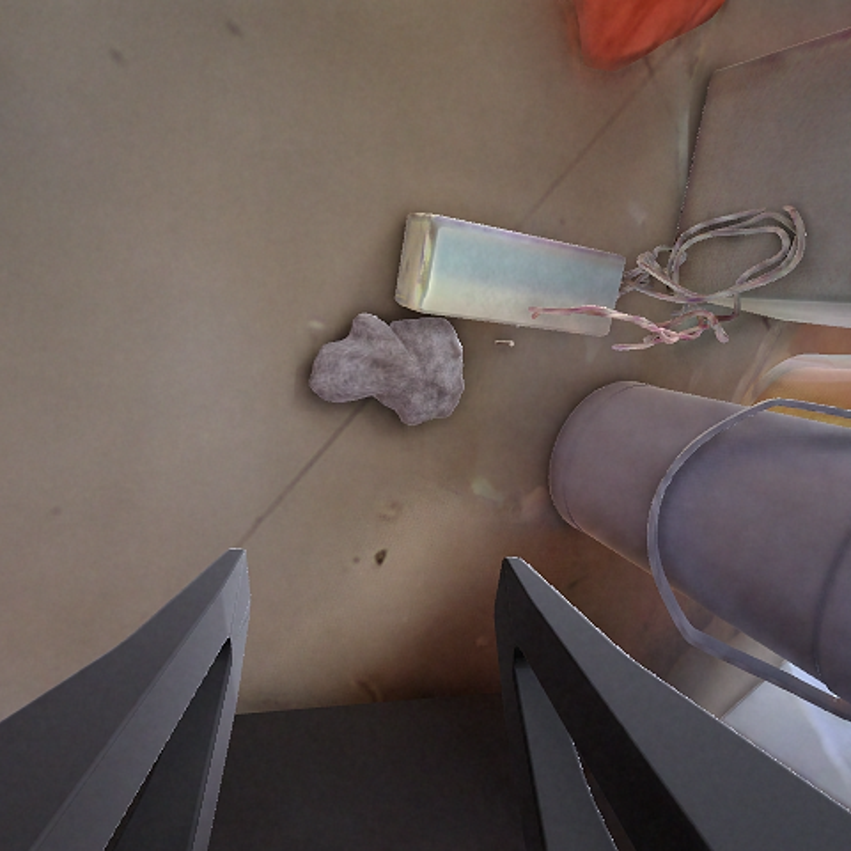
With respect to the gripper tips, the lateral displacement of the grey cloth at (433, 357) is four centimetres right.
Along the tool axis, the pale power strip at (539, 279) sits beyond the tool tip by thirty-five centimetres.
The pale power strip at (539, 279) is positioned to the gripper's right.
Comparing distances from the fingertips to the spot at (470, 745) and to the grey-purple container at (782, 523), the shorter one belongs to the grey-purple container at (782, 523).
Ignoring sideways offset, the grey cloth at (433, 357) is ahead of the fingertips along the gripper's axis by thirty-one centimetres.
